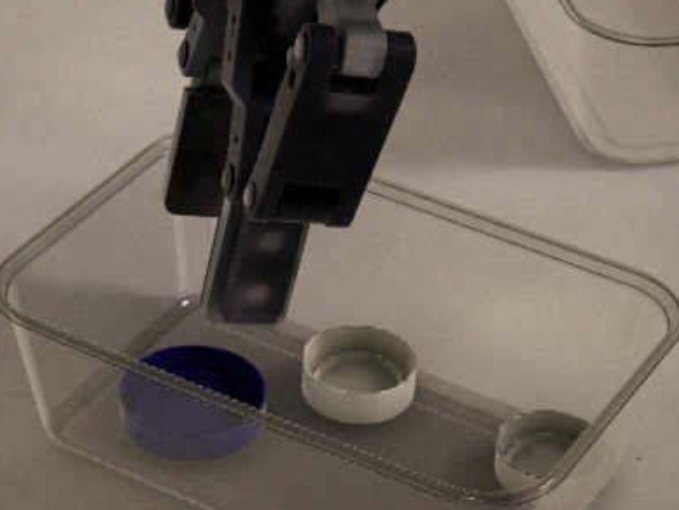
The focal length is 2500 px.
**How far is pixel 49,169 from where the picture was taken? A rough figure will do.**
around 32 inches

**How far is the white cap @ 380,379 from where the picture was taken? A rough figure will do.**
around 28 inches

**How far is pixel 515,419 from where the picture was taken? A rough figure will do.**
around 27 inches

